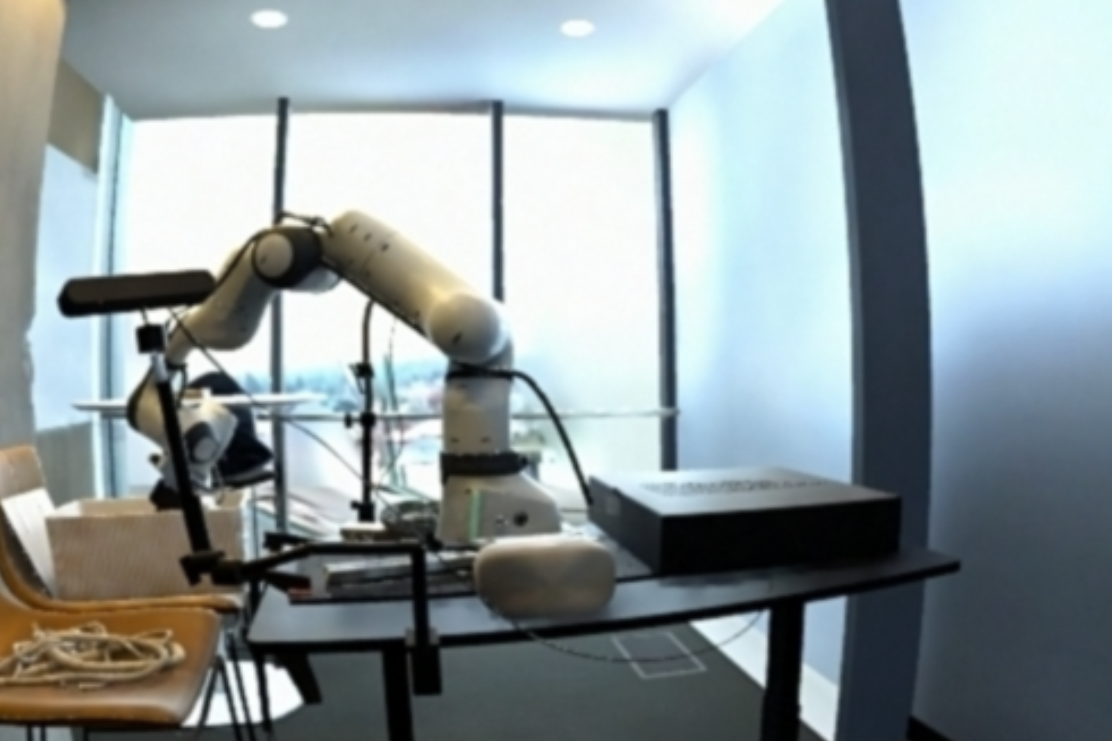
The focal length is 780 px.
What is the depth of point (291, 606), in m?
1.000
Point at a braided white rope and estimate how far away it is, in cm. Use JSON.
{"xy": [103, 640], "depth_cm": 99.2}
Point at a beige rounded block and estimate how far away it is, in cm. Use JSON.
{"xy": [546, 578], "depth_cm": 96.0}
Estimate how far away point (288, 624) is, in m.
0.923
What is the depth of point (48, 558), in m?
1.234
